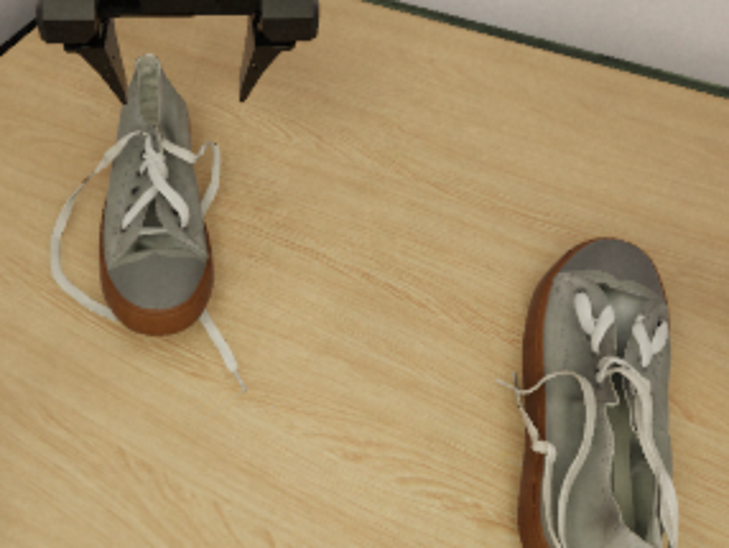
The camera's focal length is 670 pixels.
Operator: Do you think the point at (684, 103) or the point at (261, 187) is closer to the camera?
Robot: It looks like the point at (261, 187) is nearer.
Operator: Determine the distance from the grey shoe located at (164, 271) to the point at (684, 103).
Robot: Approximately 56.0 cm.
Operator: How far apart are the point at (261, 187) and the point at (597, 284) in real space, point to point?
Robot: ~27.1 cm
